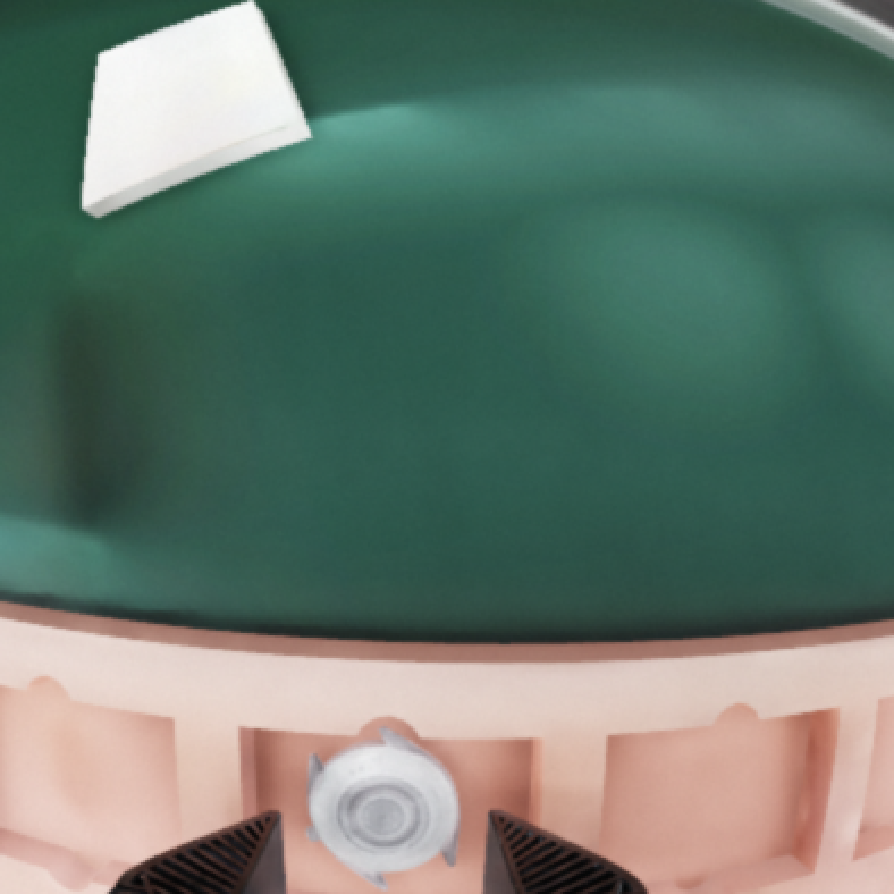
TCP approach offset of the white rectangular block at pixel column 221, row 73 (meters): 0.039
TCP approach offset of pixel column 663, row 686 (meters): 0.010
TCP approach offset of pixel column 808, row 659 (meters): 0.010
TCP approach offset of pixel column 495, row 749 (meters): 0.026
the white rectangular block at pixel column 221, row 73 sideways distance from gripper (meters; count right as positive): -0.067
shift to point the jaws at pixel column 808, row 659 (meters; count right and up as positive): +0.124, +0.041
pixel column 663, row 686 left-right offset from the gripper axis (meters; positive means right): +0.074
